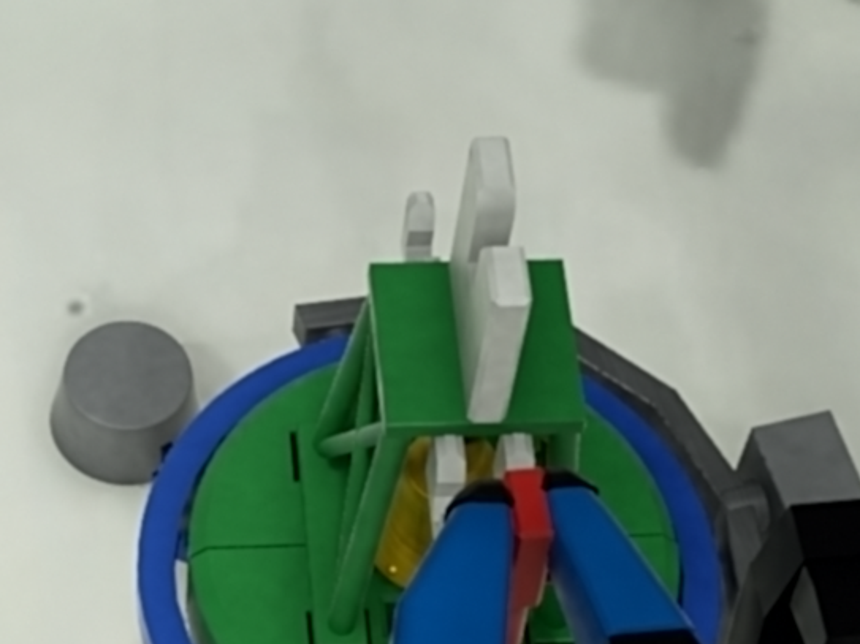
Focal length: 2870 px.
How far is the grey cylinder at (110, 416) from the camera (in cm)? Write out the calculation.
Real size ≈ 3.8 cm
Edges: (76, 468), (167, 332)
Apparent size = √((167 - 76)² + (468 - 332)²) = 164 px
Distance from the camera = focal length × real size / apparent size = 2870 × 3.8 / 164 = 66.5 cm
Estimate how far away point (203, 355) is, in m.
0.678
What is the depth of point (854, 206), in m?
0.709
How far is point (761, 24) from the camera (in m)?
0.735
